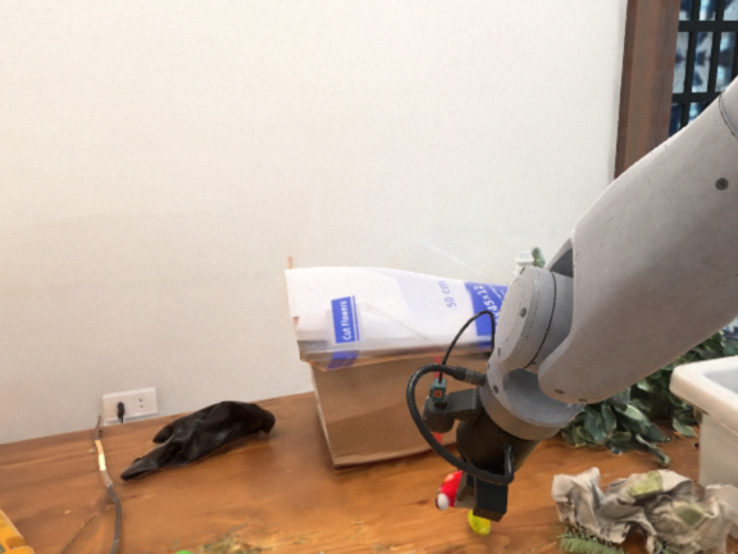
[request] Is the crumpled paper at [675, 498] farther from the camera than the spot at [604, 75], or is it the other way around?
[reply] Farther: the spot at [604, 75]
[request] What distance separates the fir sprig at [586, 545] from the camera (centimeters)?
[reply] Depth: 58.5 cm.
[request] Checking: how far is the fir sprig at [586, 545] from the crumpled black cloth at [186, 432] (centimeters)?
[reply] I'd say 52.7 cm.
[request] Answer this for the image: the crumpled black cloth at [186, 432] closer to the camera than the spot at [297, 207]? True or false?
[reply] True.
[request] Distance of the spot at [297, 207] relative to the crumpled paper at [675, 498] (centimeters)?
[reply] 113.1 cm or so.
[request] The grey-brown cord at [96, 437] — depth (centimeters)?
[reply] It's 86.3 cm away.
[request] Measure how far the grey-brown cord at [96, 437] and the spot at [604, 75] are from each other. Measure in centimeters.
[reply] roughly 157.8 cm
